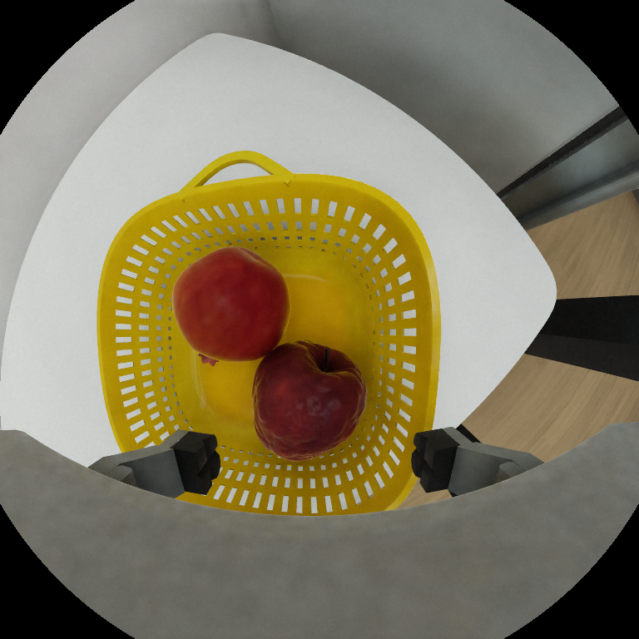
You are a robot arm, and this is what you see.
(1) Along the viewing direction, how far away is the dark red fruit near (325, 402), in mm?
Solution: about 117 millimeters
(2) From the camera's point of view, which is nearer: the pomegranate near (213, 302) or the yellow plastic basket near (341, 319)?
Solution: the pomegranate
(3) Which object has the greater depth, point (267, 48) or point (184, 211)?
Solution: point (267, 48)
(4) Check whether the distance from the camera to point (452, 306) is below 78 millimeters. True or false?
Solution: false
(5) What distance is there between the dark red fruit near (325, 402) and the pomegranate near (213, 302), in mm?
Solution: about 72 millimeters
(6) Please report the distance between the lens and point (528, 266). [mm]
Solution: about 170 millimeters
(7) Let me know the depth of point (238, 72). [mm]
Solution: about 186 millimeters
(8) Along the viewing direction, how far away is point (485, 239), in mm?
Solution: about 173 millimeters
